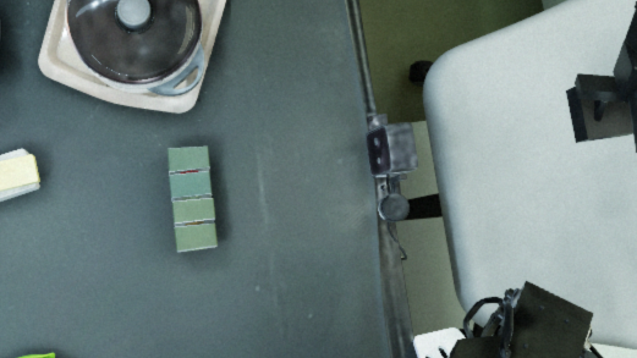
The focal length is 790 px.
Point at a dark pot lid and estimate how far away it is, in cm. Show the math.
Position in the image: (126, 15)
Edges: (64, 17), (201, 17)
Apparent size = 201 − 64 = 137 px
True size ≈ 11.7 cm
Depth = focal length × true size ÷ apparent size = 790 × 11.7 ÷ 137 = 67.5 cm
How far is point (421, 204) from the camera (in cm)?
141.8
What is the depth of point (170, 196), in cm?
73.8
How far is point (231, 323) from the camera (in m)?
0.73
